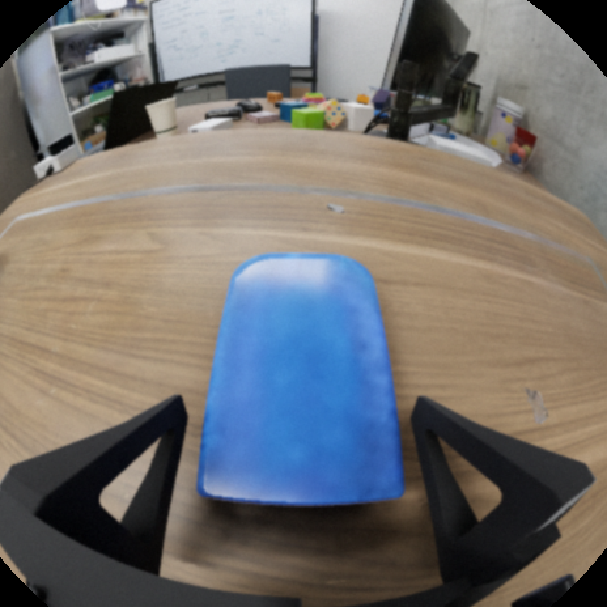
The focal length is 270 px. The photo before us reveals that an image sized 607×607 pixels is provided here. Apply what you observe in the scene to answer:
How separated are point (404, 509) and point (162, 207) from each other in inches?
12.55

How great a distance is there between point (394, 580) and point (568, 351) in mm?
217

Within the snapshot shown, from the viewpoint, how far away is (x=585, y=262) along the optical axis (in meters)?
0.232

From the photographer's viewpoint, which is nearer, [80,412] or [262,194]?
[80,412]

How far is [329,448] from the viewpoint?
9.1cm

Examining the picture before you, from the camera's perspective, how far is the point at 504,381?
132 mm

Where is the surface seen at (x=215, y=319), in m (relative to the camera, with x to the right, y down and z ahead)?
(-0.054, 0.010, 0.157)

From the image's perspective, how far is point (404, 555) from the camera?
7.7cm

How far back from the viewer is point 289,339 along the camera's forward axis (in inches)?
4.78

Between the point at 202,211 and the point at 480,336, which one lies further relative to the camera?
the point at 202,211

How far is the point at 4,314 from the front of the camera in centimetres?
15.2

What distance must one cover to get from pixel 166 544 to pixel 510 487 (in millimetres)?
139

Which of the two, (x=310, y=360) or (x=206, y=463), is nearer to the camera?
(x=206, y=463)

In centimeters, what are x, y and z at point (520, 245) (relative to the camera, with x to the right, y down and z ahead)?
(24.6, -6.8, 22.8)

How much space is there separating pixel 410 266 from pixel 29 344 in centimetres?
32.1

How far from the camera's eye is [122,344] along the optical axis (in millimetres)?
143

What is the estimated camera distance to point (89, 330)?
0.148m
